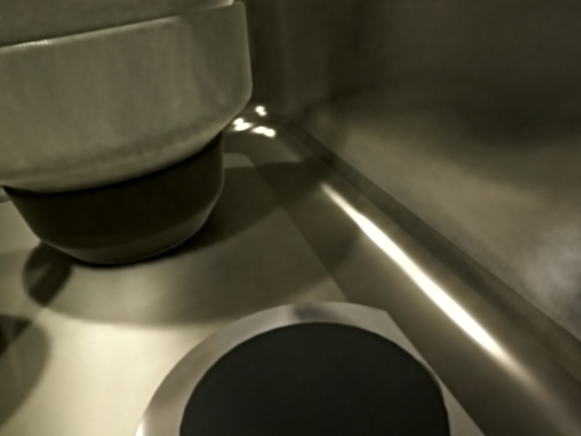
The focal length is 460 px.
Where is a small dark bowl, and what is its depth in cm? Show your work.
Position in the image: (131, 220)
Opposite edges: (32, 231), (223, 184)
Apparent size = √((223 − 32)² + (231 − 184)²) = 197 px
Real size ≈ 9.8 cm
Depth = focal length × real size ÷ apparent size = 460 × 9.8 ÷ 197 = 22.9 cm
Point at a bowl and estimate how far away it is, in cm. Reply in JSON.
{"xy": [92, 137], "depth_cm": 17.2}
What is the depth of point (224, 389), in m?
0.150
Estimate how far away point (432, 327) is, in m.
0.162
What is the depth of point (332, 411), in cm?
13.6
